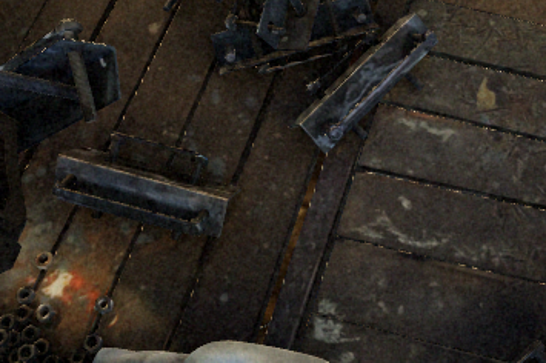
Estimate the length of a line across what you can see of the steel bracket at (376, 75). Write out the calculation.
Actual size ≈ 13.9 cm
Endpoints: (309, 135), (429, 30)
Apparent size = √((429 - 309)² + (135 - 30)²) = 159 px
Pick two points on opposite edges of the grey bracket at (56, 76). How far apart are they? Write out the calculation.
Actual size ≈ 5.4 cm
Endpoints: (40, 38), (76, 122)
Apparent size = √((76 - 40)² + (122 - 38)²) = 91 px
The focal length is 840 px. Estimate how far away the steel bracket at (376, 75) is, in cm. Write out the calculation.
Distance from the camera = focal length · actual size / apparent size = 840 · 13.9 / 159 = 73.4 cm
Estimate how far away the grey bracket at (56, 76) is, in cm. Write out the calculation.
Distance from the camera = focal length · actual size / apparent size = 840 · 5.4 / 91 = 49.8 cm
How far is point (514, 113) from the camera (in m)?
0.744
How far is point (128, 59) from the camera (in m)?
0.782
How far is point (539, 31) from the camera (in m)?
0.785
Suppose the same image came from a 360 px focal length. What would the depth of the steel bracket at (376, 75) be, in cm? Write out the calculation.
Distance from the camera = focal length · actual size / apparent size = 360 · 13.9 / 159 = 31.5 cm
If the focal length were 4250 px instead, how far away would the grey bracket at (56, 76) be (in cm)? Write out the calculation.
Distance from the camera = focal length · actual size / apparent size = 4250 · 5.4 / 91 = 252.2 cm
